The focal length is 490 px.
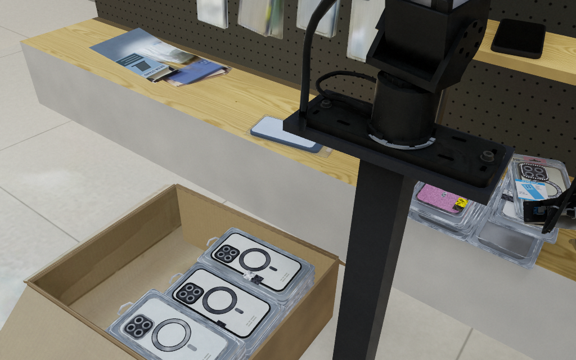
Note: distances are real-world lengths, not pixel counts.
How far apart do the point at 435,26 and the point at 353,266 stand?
0.320 metres

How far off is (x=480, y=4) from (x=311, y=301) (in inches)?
20.44

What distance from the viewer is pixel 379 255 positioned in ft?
1.904

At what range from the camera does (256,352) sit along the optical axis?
0.675m

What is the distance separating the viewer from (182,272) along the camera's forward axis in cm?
99.0

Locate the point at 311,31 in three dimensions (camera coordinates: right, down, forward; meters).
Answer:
(0.023, -0.144, 0.473)

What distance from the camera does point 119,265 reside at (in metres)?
0.923

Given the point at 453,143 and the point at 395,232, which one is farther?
the point at 395,232

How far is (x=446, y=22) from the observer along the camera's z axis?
0.395 metres

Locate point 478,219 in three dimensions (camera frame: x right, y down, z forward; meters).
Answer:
(0.320, 0.066, 0.818)

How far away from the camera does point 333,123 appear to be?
509 mm

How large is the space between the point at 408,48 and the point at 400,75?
0.024m

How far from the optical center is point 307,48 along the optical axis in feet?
1.633

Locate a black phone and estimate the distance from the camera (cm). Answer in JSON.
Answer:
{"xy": [527, 45], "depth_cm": 74.7}

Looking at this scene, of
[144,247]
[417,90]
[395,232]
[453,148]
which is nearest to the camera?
[417,90]

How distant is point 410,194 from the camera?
56.1cm

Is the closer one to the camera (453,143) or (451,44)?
(451,44)

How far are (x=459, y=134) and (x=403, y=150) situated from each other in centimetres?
7.1
